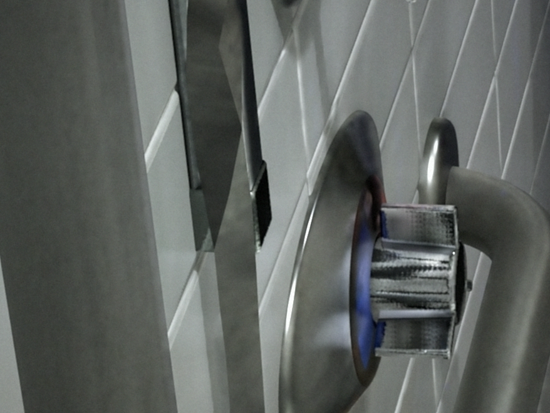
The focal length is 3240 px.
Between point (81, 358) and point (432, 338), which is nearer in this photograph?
point (81, 358)

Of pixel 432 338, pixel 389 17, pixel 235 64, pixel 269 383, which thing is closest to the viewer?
pixel 235 64

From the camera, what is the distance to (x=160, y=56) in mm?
1102

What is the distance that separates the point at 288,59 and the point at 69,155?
55.0cm

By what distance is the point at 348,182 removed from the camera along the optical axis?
1.374 m

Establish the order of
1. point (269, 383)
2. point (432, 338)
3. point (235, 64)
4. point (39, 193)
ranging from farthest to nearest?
point (432, 338), point (269, 383), point (235, 64), point (39, 193)

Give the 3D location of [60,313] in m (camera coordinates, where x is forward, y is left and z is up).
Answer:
(0.780, 0.052, -0.026)

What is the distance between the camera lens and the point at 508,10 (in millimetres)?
1878

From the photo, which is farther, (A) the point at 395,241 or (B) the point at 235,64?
(A) the point at 395,241

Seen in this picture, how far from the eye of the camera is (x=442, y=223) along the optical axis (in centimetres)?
137.7

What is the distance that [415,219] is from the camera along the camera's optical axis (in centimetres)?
137.9

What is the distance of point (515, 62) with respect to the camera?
75.42 inches

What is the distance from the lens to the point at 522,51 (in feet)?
6.380

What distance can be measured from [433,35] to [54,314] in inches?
34.13

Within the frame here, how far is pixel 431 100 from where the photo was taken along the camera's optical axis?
5.358ft

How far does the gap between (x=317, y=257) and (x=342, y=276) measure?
0.062ft

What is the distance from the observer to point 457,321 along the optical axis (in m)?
1.387

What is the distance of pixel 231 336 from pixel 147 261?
82mm

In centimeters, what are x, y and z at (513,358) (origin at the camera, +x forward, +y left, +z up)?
(150.0, -11.1, -7.1)

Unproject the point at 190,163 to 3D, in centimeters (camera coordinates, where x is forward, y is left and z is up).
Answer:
(114.4, 3.0, 1.5)

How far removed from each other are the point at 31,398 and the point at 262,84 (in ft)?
1.534

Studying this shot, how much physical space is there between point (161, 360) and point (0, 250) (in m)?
0.050

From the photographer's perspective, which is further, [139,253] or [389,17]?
[389,17]
